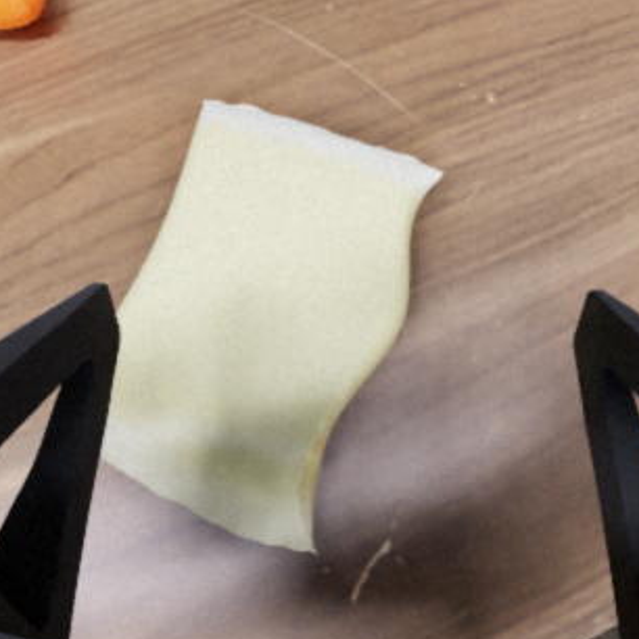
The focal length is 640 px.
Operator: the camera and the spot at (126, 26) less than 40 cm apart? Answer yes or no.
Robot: yes
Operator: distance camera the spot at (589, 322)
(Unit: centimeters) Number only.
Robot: 11.2
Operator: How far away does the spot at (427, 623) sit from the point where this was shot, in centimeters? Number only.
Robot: 17.6
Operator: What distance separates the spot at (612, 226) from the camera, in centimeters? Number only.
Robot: 19.3
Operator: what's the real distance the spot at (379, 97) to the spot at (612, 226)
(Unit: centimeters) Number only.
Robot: 8.8
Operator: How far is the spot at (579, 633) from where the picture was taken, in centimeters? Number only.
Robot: 17.4
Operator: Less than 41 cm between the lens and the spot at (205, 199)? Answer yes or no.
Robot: yes
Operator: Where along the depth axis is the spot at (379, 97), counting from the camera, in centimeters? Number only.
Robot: 20.0
